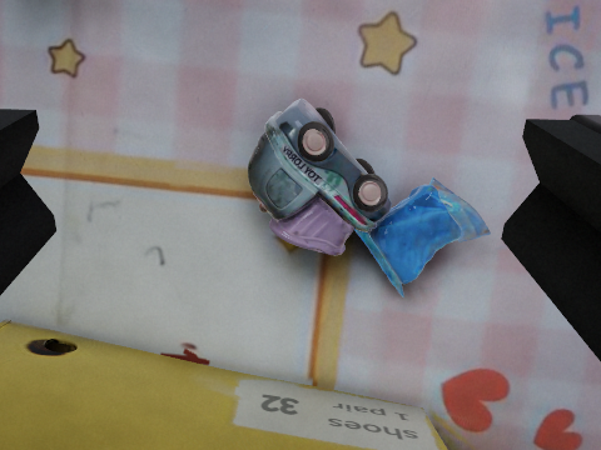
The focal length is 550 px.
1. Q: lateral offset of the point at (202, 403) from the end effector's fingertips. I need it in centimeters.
left: 3.4 cm
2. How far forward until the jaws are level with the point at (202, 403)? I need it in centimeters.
about 7.8 cm
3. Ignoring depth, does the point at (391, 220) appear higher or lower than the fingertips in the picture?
lower
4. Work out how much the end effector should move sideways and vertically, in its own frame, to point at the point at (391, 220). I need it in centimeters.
right: 4.7 cm; down: 6.5 cm
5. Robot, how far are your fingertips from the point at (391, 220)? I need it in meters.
about 0.137 m
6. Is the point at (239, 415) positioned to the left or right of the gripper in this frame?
left
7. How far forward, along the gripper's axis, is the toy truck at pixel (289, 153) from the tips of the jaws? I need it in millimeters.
about 101 mm
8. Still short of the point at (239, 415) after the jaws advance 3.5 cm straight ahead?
yes
